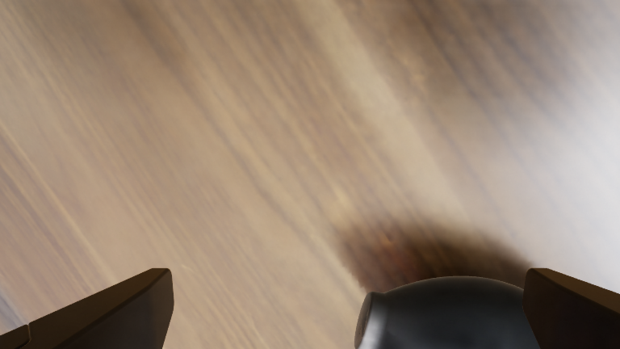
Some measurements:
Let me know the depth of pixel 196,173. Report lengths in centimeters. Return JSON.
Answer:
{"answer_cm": 21.7}
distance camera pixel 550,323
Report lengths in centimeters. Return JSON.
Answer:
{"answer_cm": 9.7}
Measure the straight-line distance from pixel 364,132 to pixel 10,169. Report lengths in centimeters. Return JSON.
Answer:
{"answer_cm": 19.0}
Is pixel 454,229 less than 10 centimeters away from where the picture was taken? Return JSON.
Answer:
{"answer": false}
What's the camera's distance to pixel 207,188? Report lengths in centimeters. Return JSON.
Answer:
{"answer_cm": 21.7}
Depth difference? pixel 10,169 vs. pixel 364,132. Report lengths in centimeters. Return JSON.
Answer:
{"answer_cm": 6.5}
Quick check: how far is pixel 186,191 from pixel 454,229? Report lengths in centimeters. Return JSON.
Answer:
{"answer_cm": 11.9}
